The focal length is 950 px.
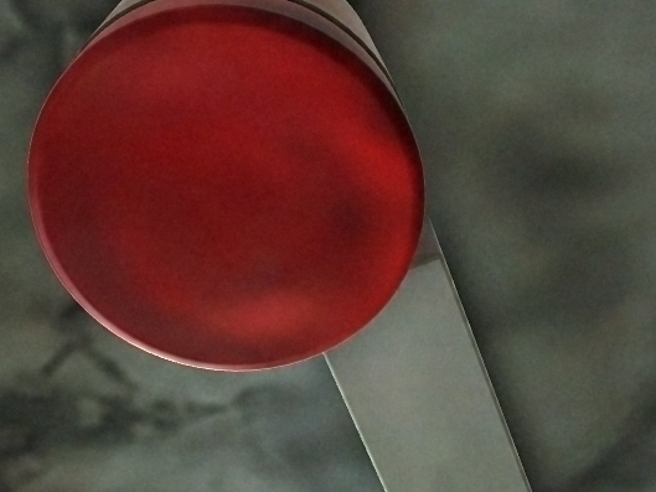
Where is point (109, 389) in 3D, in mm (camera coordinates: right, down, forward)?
(-40, 26, 174)

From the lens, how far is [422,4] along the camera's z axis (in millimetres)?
148

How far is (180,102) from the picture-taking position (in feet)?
0.326

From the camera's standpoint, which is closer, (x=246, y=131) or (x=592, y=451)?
(x=246, y=131)

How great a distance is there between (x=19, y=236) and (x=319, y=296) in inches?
2.91

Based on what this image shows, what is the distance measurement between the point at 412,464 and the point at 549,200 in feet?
0.166

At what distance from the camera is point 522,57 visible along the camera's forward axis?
152 millimetres

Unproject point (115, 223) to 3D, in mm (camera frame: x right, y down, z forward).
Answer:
(-23, -2, 105)

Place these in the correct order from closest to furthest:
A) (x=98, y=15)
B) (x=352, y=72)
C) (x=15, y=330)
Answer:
(x=352, y=72) < (x=98, y=15) < (x=15, y=330)

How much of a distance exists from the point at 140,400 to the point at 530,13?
0.317 feet

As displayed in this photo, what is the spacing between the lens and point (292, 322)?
4.34 inches

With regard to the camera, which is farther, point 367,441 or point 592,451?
point 592,451

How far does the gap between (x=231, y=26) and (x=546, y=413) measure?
0.111 meters

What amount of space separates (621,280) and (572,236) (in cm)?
1.3

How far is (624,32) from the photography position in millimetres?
151

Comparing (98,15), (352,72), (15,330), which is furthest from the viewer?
(15,330)

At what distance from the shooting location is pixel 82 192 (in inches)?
4.06

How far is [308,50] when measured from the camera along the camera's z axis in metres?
0.097

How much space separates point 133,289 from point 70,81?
2.5 centimetres

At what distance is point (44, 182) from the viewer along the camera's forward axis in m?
0.103

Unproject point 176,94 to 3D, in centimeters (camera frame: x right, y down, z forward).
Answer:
(-1.6, -1.6, 9.9)

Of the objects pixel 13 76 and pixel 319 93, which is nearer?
pixel 319 93

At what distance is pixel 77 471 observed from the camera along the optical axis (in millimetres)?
181
